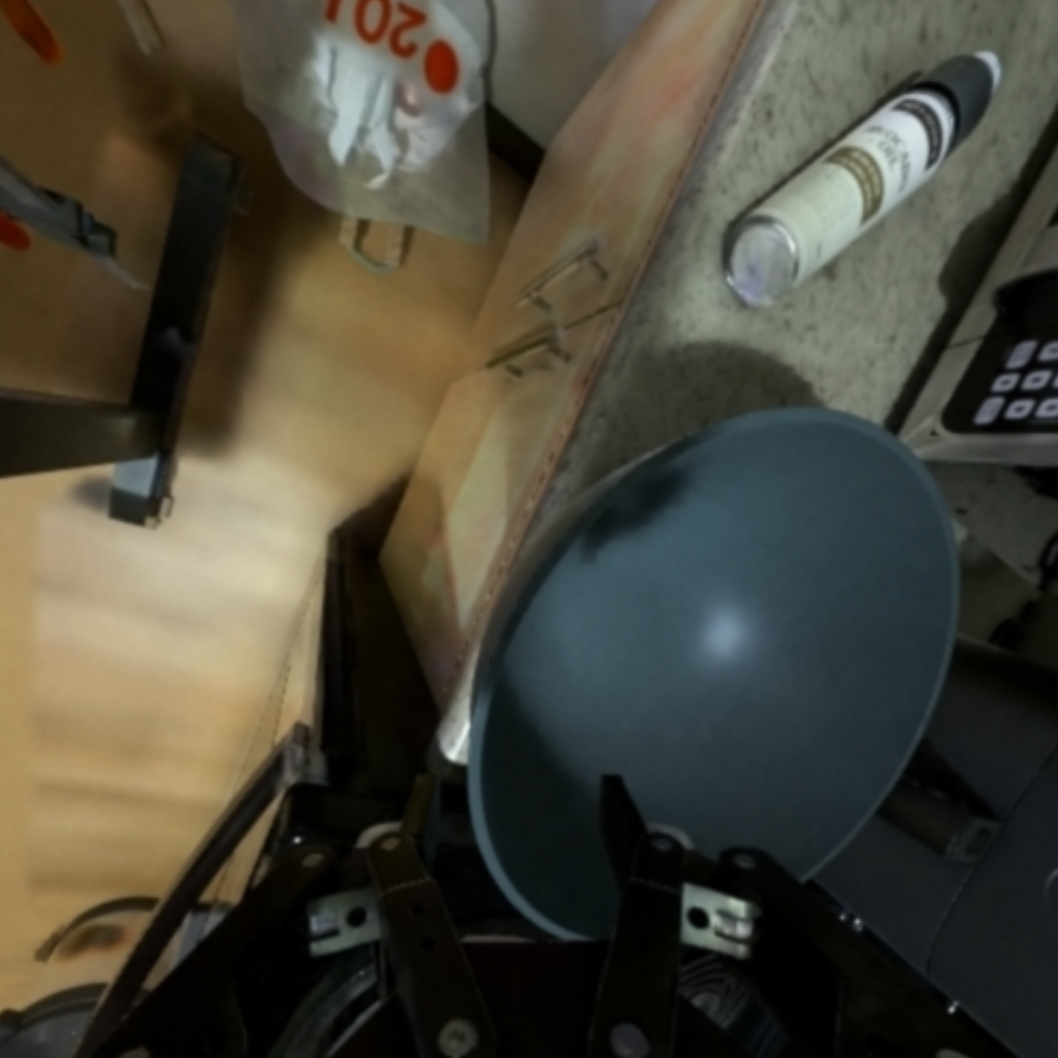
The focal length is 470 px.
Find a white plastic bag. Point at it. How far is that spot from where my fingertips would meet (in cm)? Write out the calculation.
Where the fingertips would meet: pixel (519, 797), depth: about 17.2 cm
White plastic bag: pixel (391, 67), depth: about 68.9 cm
Ahead = object depth - fingertip depth = 68.9 - 17.2 = 51.7 cm
Right of the fingertips: about -16.8 cm
Down from the fingertips: about -83.5 cm
Straight-line distance = sqrt(ahead^2 + right^2 + down^2) = sqrt(51.7^2 + (-16.8)^2 + (-83.5)^2) = 99.6 cm
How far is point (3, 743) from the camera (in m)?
0.991
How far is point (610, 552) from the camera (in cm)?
32.7
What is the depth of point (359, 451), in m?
1.058
